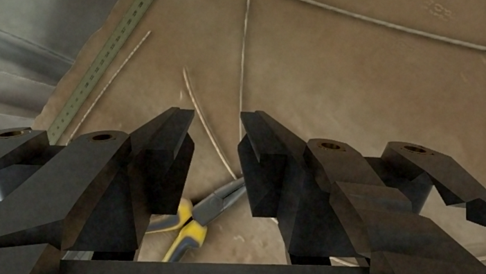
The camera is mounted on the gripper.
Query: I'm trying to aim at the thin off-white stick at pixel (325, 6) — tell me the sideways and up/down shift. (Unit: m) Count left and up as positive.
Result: (-0.085, 0.074)
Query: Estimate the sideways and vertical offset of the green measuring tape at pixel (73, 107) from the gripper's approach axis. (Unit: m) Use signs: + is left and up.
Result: (0.159, -0.011)
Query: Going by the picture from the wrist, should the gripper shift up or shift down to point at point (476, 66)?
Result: up
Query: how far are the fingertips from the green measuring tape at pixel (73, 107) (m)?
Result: 0.202
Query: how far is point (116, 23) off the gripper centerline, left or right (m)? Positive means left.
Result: 0.104
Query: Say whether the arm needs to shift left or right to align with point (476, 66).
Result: right
